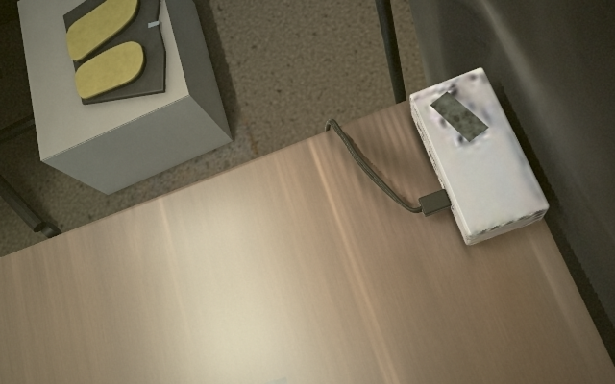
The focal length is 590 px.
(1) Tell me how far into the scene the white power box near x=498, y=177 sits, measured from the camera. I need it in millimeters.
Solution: 501 millimetres
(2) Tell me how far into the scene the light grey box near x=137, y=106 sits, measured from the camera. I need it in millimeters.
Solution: 1348 millimetres
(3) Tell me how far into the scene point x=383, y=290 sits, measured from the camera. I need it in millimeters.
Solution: 541 millimetres
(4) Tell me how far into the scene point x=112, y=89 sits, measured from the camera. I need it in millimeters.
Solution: 1348 millimetres
